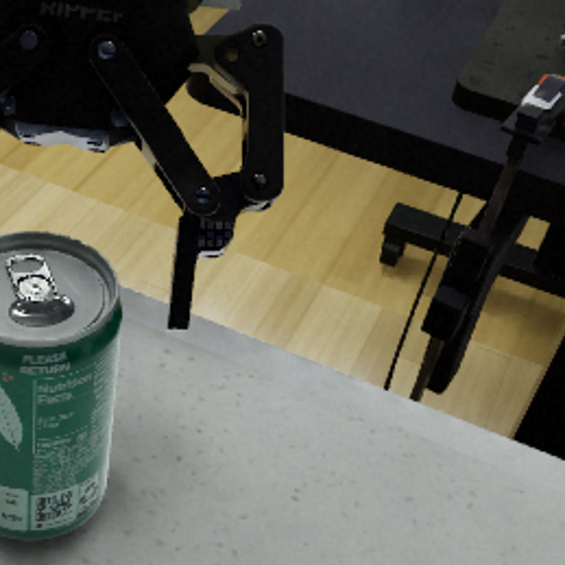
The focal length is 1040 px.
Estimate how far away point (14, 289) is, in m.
0.331
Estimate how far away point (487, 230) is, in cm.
55.2
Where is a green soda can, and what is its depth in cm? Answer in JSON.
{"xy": [14, 341], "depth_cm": 31.3}
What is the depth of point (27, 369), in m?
0.318
